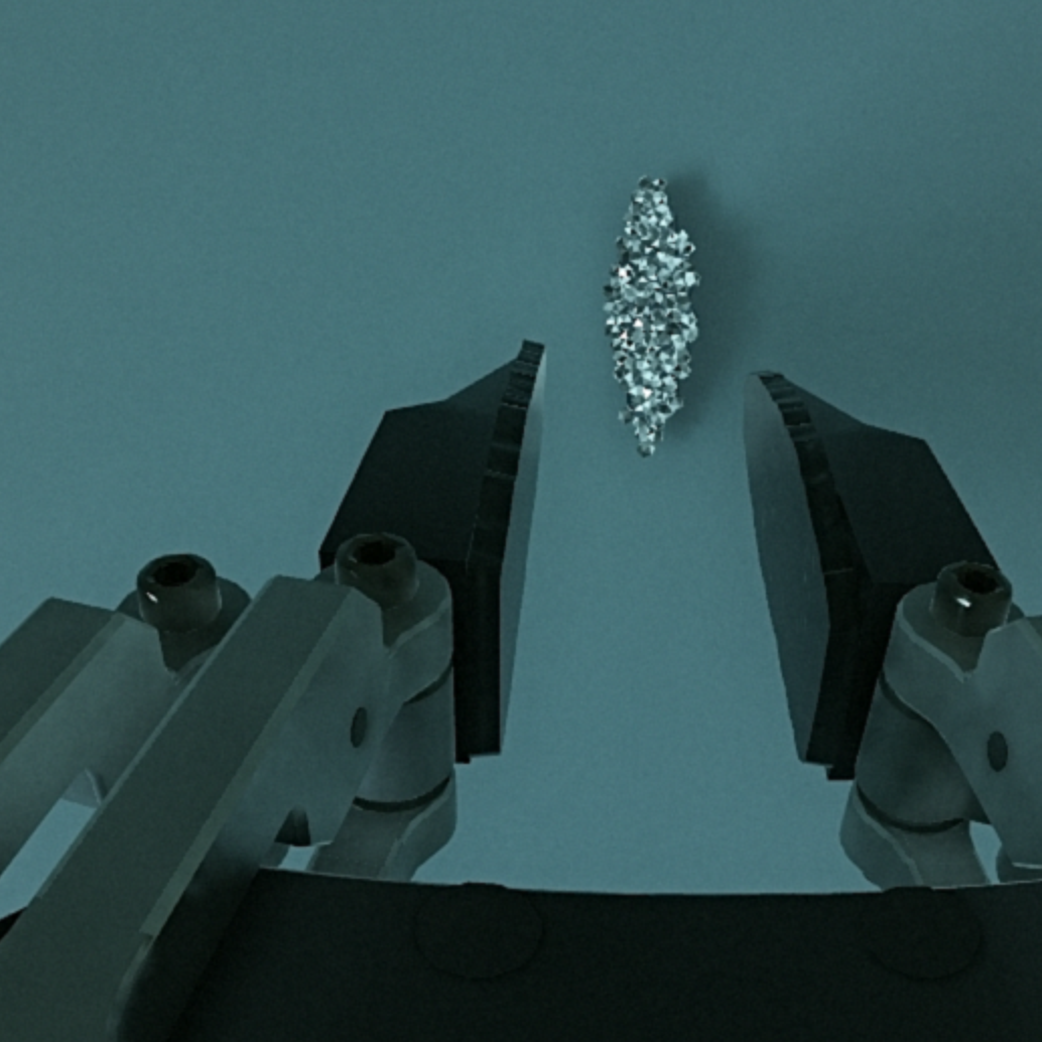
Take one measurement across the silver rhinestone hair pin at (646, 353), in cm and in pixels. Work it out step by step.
Physical size ≈ 4.3 cm
Edges: (640, 453), (659, 177)
Apparent size = √((659 - 640)² + (453 - 177)²) = 277 px
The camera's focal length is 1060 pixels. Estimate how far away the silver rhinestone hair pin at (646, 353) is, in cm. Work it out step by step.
Depth = focal length · physical size / apparent size = 1060 · 4.3 / 277 = 16.5 cm
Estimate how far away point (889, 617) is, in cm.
7.6
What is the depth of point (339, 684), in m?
0.055
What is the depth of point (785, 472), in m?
0.100
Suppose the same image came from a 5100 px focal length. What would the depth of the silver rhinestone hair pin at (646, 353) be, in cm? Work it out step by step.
Depth = focal length · physical size / apparent size = 5100 · 4.3 / 277 = 79.2 cm
